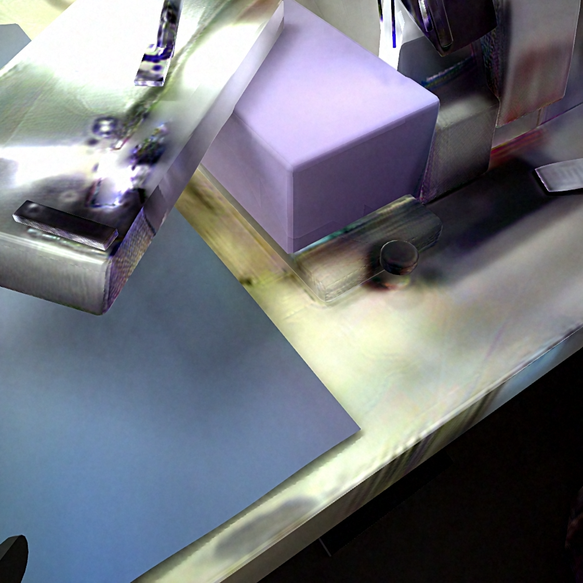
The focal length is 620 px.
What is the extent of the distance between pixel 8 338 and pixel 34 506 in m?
0.101

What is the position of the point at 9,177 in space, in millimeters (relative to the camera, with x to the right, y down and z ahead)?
(-126, -51, 278)

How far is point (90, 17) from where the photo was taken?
368mm

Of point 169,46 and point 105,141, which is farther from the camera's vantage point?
point 169,46

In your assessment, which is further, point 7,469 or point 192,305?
point 192,305

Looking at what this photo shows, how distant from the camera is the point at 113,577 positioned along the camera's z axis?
260 millimetres

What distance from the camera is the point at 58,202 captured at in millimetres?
268

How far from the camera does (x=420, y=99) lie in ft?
1.140

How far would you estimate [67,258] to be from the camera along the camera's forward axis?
0.253 metres

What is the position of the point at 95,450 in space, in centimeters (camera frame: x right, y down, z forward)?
(-9.3, 7.6, 29.6)

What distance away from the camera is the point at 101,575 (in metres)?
0.261

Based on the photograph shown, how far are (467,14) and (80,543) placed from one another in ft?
1.091

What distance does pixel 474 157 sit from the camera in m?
0.409

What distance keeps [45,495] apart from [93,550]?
0.123 feet

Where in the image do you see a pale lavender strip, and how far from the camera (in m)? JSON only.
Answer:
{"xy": [554, 173], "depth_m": 0.424}

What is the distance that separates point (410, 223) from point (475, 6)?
0.125 meters

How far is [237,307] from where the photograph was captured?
35.0 cm

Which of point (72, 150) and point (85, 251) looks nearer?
point (85, 251)
